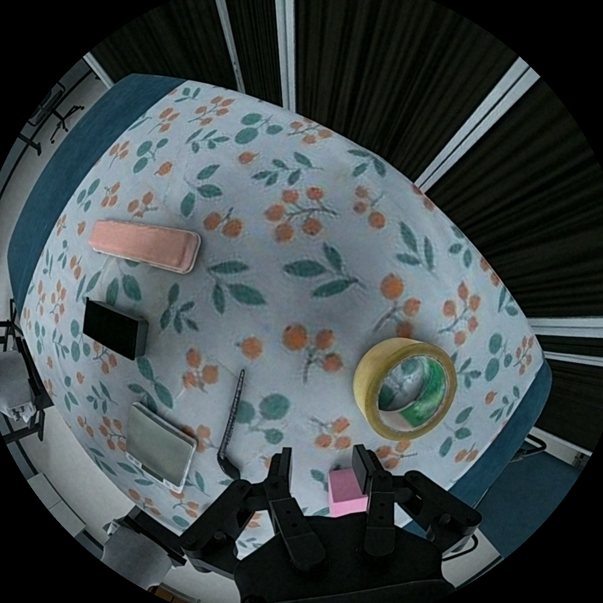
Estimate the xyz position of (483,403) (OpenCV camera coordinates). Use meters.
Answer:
(0.265, 0.148, 0.231)

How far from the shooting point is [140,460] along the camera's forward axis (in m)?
0.210

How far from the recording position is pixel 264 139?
9.86 inches

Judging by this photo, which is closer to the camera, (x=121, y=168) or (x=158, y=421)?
(x=158, y=421)

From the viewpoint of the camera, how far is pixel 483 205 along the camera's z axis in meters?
0.418

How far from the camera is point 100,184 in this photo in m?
0.250

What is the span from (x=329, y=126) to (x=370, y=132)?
154 mm

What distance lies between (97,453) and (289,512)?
0.443 m

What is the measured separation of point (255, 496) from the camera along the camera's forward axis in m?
0.089

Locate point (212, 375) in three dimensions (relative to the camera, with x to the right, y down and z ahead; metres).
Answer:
(-0.101, 0.085, 0.235)

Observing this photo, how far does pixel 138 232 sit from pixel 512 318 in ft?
1.756

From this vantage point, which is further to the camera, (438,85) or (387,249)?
(438,85)

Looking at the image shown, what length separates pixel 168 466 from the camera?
0.211m

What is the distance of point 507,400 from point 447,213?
0.568 meters

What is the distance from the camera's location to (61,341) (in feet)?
0.773

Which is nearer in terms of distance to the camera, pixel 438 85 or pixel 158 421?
pixel 158 421

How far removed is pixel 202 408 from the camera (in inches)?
9.16
